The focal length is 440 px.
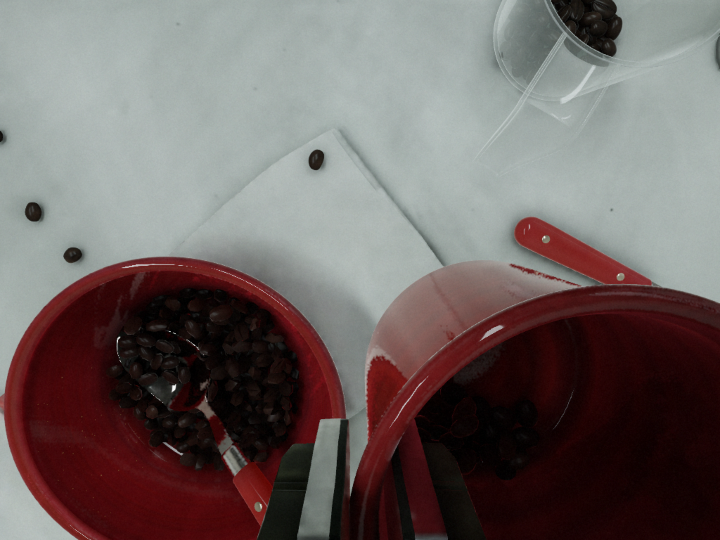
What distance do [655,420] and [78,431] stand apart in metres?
0.268

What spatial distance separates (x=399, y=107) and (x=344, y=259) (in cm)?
9.1

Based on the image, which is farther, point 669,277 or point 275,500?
point 669,277

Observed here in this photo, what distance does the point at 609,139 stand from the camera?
25.1 centimetres

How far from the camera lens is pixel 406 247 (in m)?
0.253

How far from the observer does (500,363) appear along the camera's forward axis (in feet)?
0.511

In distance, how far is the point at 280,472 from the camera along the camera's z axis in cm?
8.3

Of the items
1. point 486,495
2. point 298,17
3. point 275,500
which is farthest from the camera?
point 298,17

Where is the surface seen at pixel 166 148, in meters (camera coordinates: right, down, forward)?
(-0.111, -0.070, 0.250)

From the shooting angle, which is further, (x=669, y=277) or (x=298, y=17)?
(x=669, y=277)

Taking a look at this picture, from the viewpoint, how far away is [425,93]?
24.6 centimetres

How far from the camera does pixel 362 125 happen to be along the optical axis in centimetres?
24.9

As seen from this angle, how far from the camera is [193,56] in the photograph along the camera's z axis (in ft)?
0.796

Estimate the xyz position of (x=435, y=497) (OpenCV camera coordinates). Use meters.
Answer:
(0.012, 0.037, 0.071)

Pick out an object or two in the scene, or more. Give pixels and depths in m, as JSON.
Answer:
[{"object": "red handled knife", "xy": [604, 268], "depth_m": 0.251}, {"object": "beans", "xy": [270, 409], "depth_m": 0.256}]

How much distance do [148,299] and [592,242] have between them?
0.852ft

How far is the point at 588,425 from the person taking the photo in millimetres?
147
